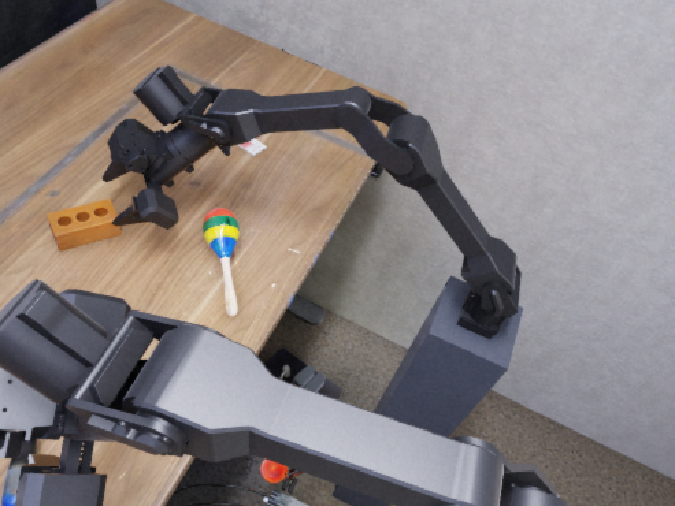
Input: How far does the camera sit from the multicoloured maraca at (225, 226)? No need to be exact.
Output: 95 cm
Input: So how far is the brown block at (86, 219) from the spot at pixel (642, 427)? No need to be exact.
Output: 166 cm
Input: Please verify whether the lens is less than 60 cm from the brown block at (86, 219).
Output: No
